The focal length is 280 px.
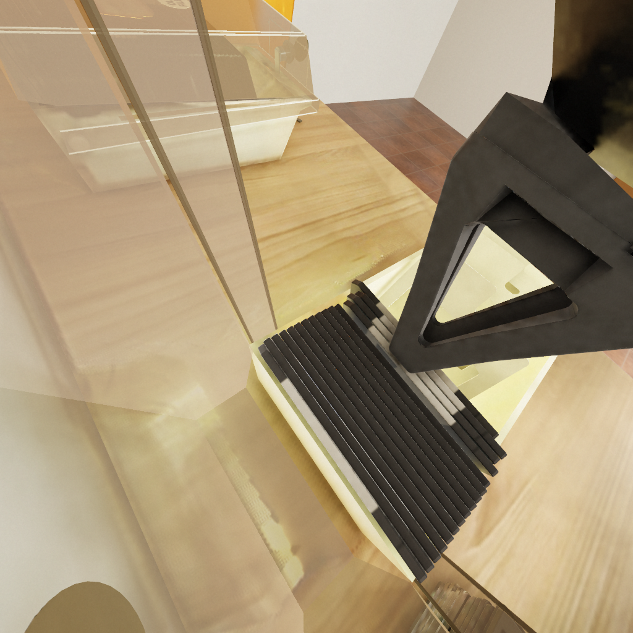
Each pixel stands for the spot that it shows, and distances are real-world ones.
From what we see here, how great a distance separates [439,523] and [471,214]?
98mm

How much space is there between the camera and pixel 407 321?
11.2 centimetres

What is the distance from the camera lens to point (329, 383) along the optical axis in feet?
0.359

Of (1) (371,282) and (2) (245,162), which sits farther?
(2) (245,162)

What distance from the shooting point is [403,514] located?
0.093 meters

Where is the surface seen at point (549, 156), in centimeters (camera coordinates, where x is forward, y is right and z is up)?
(6.5, 5.3, 3.6)

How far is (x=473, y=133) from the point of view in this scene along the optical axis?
7.3cm

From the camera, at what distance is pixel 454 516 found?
9.6 cm

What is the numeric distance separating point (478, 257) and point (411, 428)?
6.06 inches

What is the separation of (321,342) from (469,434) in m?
0.070

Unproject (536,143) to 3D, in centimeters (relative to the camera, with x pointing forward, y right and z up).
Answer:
(6.5, 5.1, 4.0)

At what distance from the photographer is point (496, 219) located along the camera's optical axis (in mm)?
79

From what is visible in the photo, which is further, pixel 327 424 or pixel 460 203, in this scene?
pixel 327 424

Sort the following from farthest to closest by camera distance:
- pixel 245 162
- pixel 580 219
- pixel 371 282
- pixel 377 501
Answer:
pixel 245 162, pixel 371 282, pixel 377 501, pixel 580 219

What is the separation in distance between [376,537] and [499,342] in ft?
0.323

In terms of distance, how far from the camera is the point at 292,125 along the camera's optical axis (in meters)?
0.314

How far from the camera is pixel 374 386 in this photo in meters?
0.114

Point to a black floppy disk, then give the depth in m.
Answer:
[290,344], 0.114 m
